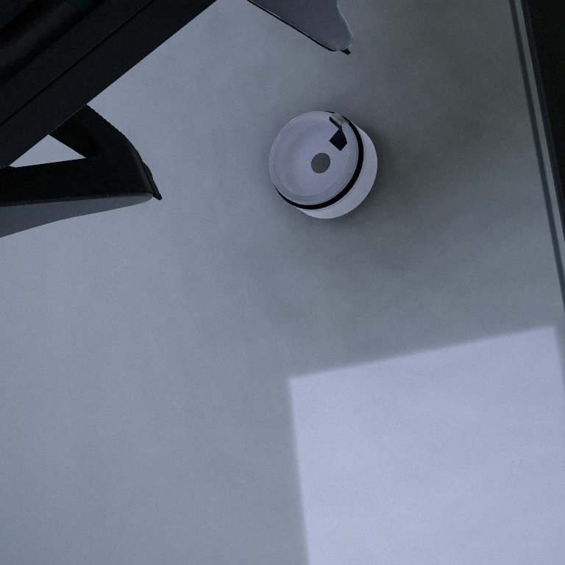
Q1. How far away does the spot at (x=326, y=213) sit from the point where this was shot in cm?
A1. 29.2 centimeters.

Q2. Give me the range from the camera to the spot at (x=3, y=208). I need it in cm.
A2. 19.8 centimeters.

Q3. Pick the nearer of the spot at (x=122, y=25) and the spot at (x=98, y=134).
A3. The spot at (x=122, y=25).

